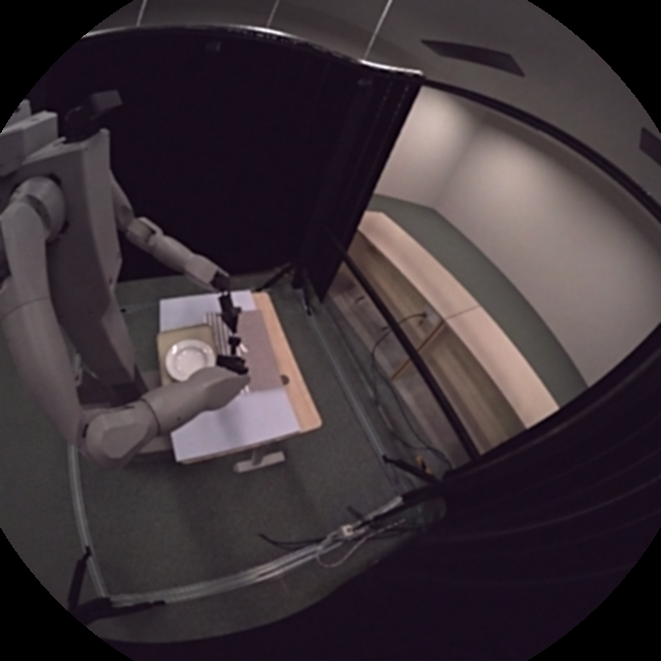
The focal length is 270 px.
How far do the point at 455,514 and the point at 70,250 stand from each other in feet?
7.521

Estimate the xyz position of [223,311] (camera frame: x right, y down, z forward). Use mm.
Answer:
(-435, -78, 1018)

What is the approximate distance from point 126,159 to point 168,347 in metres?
1.465

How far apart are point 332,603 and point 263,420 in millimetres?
1126

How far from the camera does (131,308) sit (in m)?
1.773

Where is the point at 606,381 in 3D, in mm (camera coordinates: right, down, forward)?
(1309, 242, 746)

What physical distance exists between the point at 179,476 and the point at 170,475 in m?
0.052

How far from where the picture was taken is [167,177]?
145.3 cm

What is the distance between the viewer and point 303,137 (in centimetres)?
165.9

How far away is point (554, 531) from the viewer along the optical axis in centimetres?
50.0

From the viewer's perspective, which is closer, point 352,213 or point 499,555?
point 499,555

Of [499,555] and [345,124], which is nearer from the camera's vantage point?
[499,555]

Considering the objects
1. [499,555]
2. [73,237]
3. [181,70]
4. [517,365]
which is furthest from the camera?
[517,365]

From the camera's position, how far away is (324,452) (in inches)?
63.82

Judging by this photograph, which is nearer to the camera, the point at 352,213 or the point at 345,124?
the point at 345,124

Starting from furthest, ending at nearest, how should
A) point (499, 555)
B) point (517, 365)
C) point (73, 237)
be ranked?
point (517, 365), point (499, 555), point (73, 237)

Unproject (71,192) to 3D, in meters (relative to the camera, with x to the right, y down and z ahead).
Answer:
(-0.528, -0.281, 0.300)

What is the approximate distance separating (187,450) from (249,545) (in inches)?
32.87

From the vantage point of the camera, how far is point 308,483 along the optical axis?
1.451m

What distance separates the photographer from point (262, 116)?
53.79 inches

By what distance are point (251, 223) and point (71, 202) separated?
190.2 cm

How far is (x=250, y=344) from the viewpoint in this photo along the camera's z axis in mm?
1167

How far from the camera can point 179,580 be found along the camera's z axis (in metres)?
0.797
